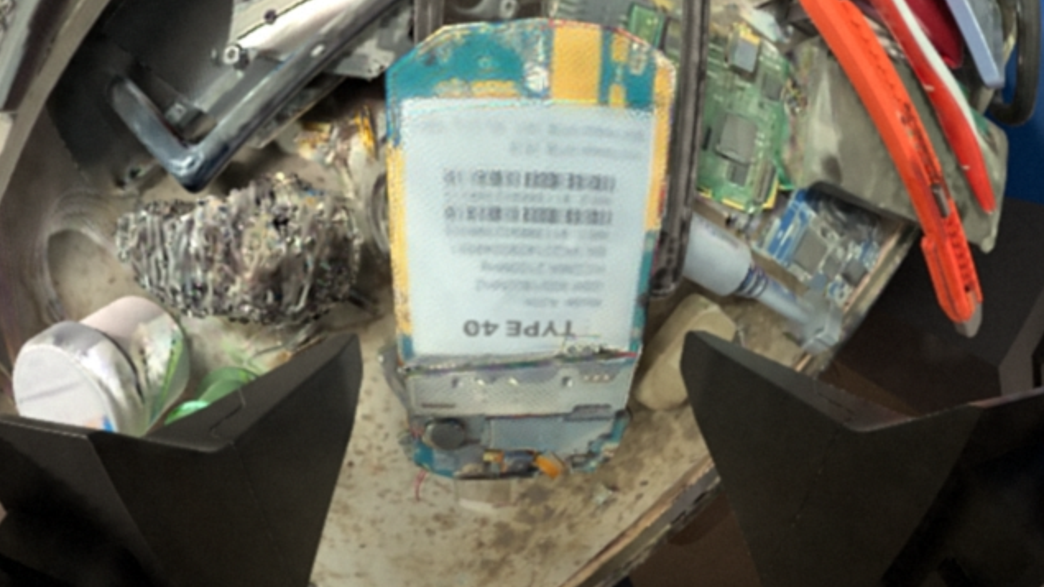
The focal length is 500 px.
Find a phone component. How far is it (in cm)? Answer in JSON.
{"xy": [492, 198], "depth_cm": 10.2}
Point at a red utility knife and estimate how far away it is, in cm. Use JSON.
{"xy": [946, 235], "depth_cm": 10.7}
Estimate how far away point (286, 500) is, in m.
0.07
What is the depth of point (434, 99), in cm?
9.3
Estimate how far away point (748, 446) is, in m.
0.08
